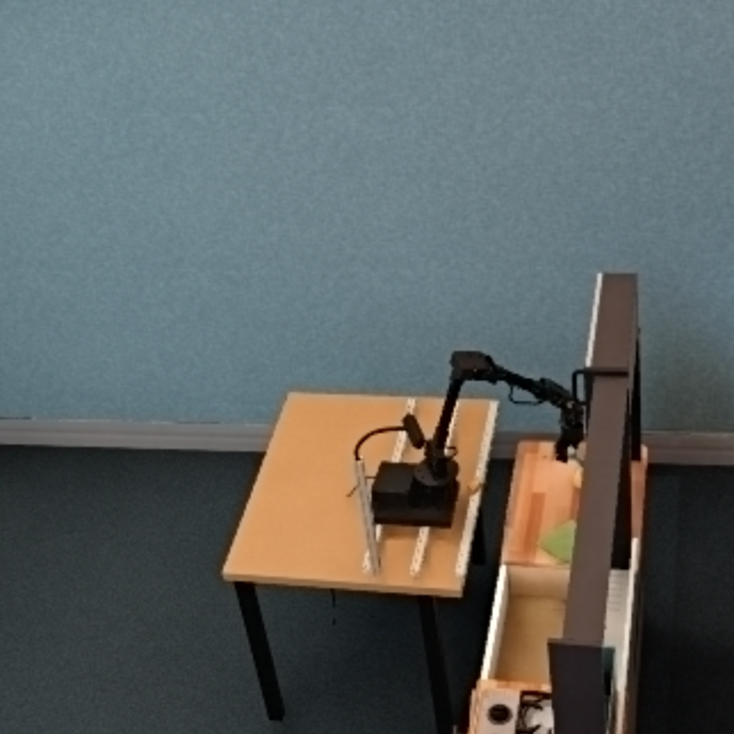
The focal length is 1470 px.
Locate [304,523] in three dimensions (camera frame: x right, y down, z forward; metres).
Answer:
(-0.149, 0.370, 3.491)

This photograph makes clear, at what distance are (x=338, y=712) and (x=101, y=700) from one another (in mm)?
638

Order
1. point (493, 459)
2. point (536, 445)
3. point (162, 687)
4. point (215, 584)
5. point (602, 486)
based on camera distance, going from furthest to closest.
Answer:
1. point (493, 459)
2. point (215, 584)
3. point (162, 687)
4. point (536, 445)
5. point (602, 486)

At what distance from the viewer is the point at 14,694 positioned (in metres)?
3.914

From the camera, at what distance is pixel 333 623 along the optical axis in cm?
390.8

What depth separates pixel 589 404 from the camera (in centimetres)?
298.6

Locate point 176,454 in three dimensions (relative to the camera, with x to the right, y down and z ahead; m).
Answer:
(-0.597, 0.276, 4.604)

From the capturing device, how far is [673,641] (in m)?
3.798

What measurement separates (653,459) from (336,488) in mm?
1158

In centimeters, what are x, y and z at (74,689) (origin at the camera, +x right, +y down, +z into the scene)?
(-78.0, 86.0, 390.3)

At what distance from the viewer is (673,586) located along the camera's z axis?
12.919ft

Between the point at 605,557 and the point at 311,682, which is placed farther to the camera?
the point at 311,682

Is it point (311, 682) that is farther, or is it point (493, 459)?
point (493, 459)

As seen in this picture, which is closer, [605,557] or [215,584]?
[605,557]

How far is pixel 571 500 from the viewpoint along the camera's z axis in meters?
3.451

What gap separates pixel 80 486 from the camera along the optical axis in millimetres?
4541

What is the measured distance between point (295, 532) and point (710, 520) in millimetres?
1282

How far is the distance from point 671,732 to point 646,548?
0.611 meters

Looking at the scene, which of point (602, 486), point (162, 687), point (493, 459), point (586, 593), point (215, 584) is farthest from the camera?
point (493, 459)

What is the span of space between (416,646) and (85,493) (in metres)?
1.226

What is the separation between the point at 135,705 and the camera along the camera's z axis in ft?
12.586

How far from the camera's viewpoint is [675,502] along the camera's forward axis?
4179 mm

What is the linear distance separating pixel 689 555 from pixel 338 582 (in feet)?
3.796
